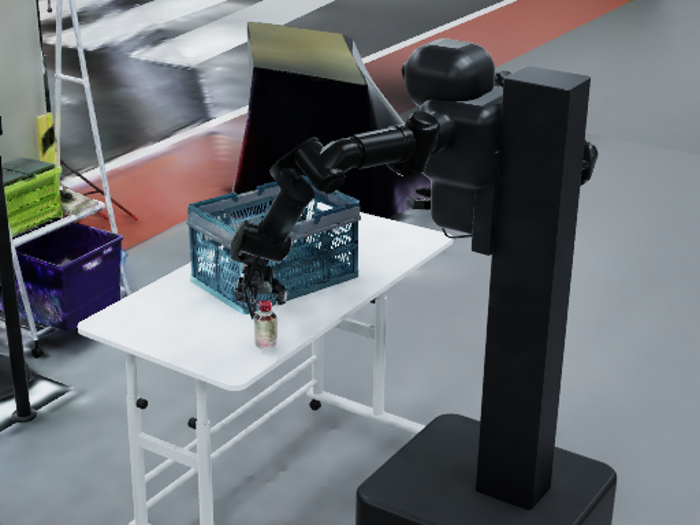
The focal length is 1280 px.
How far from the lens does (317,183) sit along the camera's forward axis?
301.0 cm

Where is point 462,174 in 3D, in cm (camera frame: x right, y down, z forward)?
(29.1, -22.7, 329.1)

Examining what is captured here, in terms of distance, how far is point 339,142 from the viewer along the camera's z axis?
119.01 inches

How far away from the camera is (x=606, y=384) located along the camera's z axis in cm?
489.0

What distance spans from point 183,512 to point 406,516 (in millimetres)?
881

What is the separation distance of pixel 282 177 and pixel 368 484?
1.10m

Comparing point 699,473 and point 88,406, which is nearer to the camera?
point 699,473

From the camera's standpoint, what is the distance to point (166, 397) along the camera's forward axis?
479.2 cm

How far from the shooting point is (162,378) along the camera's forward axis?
16.153 ft

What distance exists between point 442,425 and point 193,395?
3.847 ft

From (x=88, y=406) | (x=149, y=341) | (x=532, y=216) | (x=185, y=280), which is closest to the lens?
(x=532, y=216)

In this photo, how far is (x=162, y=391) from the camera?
482.8cm

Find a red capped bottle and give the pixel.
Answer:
[261, 342]

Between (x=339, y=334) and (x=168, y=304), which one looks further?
(x=339, y=334)

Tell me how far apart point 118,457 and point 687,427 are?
203.0 cm

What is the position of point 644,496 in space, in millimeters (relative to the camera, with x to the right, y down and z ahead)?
(972, 774, 4215)

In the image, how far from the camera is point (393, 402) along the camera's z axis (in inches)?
187.49

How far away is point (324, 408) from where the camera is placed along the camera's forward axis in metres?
4.72
